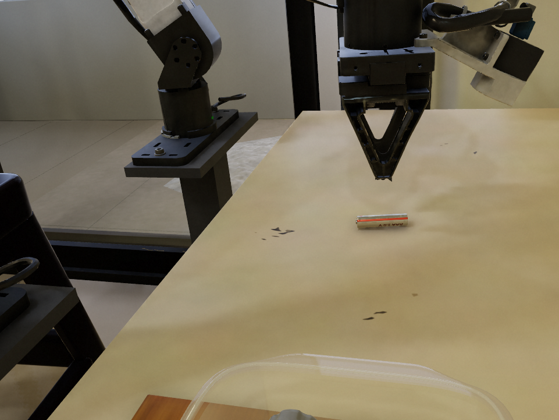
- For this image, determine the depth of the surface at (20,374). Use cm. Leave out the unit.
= 101.5
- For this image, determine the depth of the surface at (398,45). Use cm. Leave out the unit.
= 37.9
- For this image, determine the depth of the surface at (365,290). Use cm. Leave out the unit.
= 38.6
